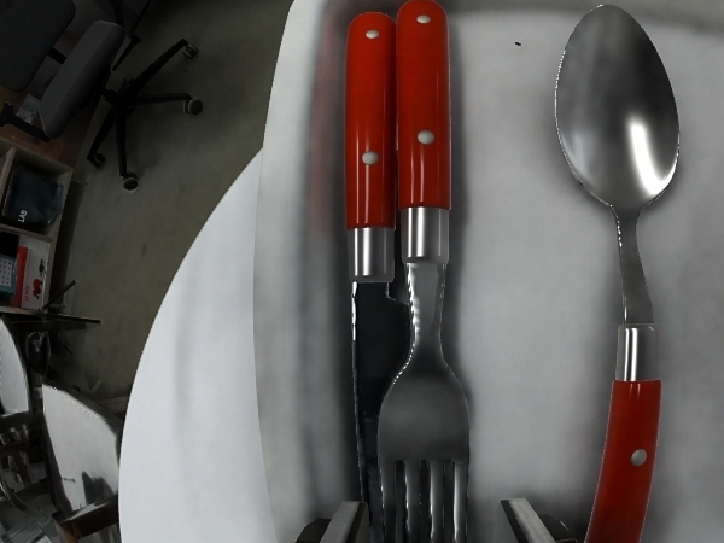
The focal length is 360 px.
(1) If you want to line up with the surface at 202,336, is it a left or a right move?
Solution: Left.
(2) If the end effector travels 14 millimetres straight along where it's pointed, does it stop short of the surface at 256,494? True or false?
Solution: True.
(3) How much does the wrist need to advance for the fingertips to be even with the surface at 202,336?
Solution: 3.3 centimetres.
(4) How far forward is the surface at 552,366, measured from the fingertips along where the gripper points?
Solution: 0.7 centimetres.
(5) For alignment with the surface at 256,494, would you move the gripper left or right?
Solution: Left.
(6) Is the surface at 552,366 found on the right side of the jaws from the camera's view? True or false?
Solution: True.
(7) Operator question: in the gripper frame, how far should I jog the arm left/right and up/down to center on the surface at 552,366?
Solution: Right: 3.2 centimetres and up: 4.4 centimetres.
